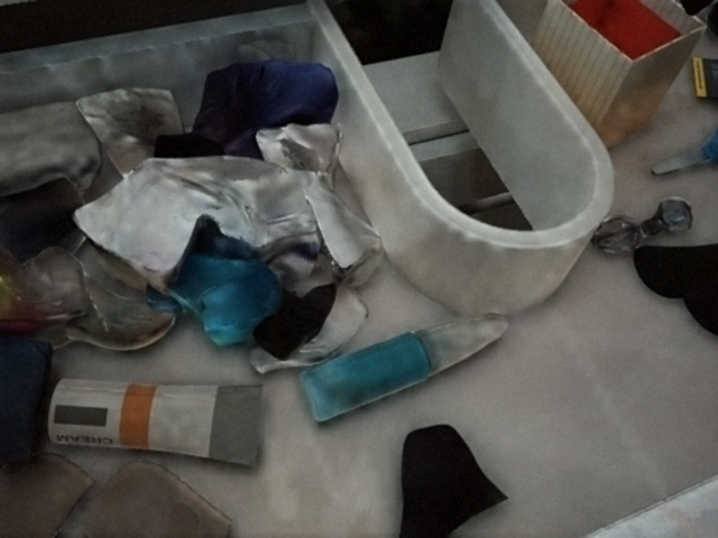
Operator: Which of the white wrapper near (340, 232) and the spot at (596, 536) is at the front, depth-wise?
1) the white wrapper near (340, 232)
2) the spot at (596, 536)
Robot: 2
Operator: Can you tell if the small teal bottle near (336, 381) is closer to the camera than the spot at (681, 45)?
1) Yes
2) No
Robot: 1
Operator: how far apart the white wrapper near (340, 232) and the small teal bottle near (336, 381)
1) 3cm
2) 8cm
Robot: 2
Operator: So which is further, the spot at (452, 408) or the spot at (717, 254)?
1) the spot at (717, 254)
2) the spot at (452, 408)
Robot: 1
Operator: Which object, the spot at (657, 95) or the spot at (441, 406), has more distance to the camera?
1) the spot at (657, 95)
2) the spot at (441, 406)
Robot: 1
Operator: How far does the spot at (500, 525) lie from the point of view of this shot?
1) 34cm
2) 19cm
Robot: 1
